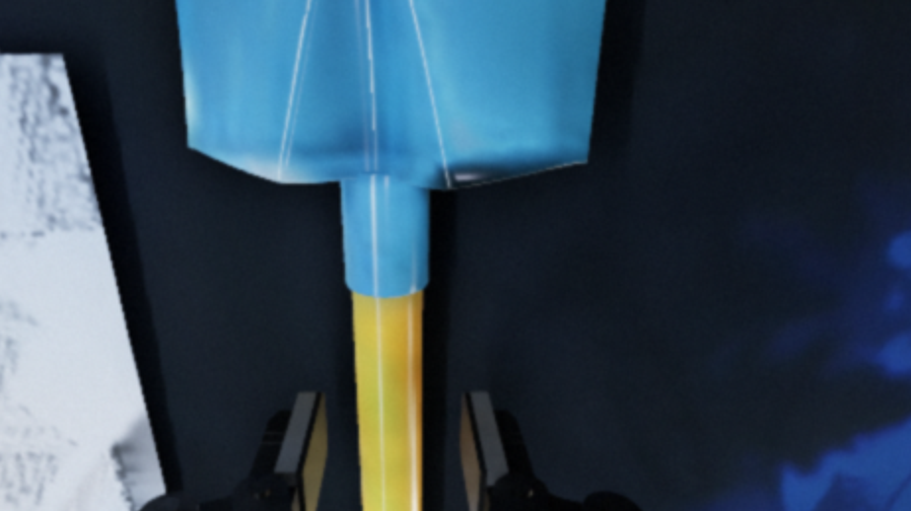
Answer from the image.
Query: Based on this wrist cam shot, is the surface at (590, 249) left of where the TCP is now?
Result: No
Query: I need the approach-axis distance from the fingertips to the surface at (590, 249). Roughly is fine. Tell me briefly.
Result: The axial distance from the jaws to the surface at (590, 249) is 2 cm.
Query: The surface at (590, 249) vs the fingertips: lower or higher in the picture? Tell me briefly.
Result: In the picture, the surface at (590, 249) appears higher than the fingertips.
